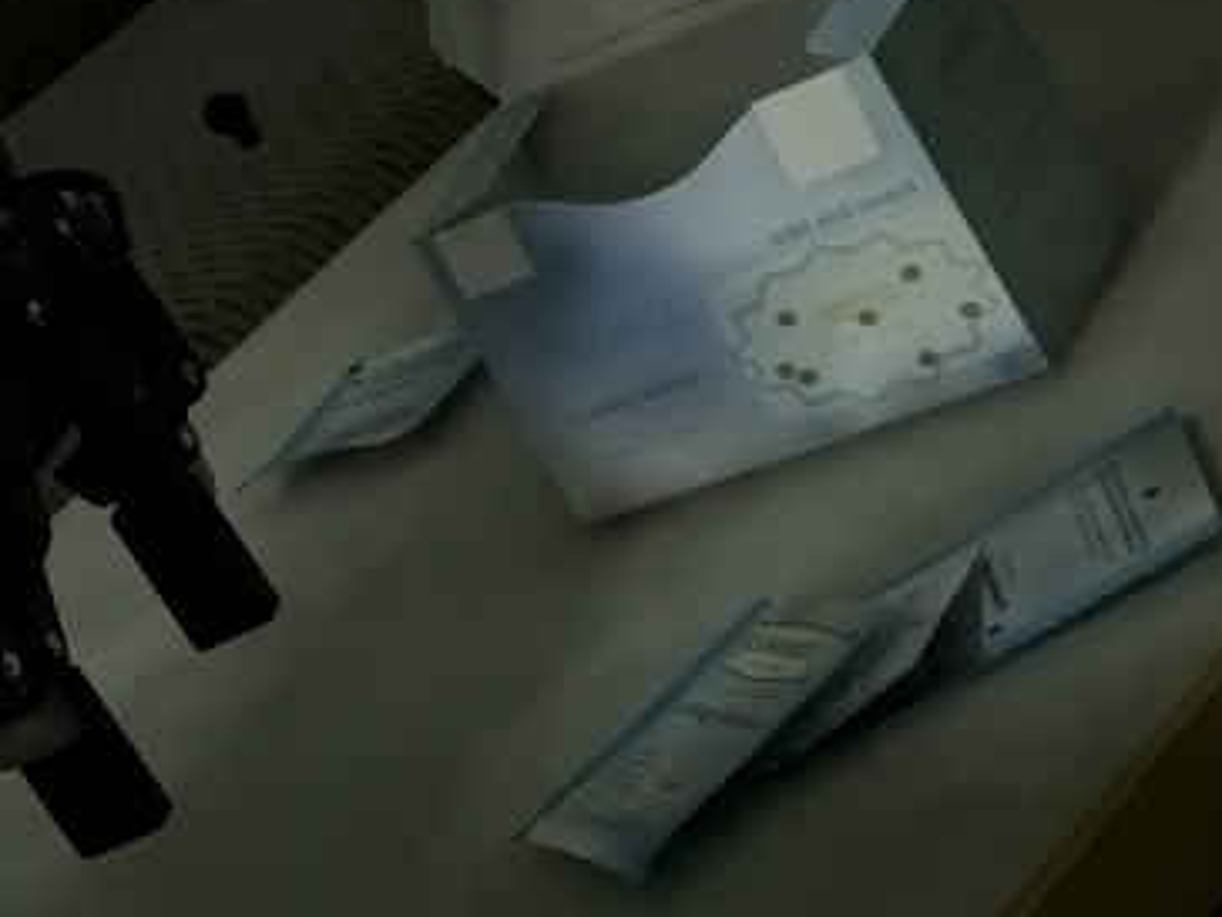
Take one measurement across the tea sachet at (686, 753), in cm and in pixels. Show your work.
Physical span ≈ 7.3 cm
Opposite edges: (584, 856), (839, 601)
Span in pixels = √((839 − 584)² + (856 − 601)²) = 361 px
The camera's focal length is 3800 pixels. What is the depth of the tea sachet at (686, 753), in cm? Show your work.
Distance = focal length × physical span ÷ span in pixels = 3800 × 7.3 ÷ 361 = 76.8 cm
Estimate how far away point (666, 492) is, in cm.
89.0
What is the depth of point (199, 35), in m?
1.755
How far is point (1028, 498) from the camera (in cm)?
76.8
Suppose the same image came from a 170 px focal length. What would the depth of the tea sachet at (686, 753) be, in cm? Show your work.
Distance = focal length × physical span ÷ span in pixels = 170 × 7.3 ÷ 361 = 3.4 cm
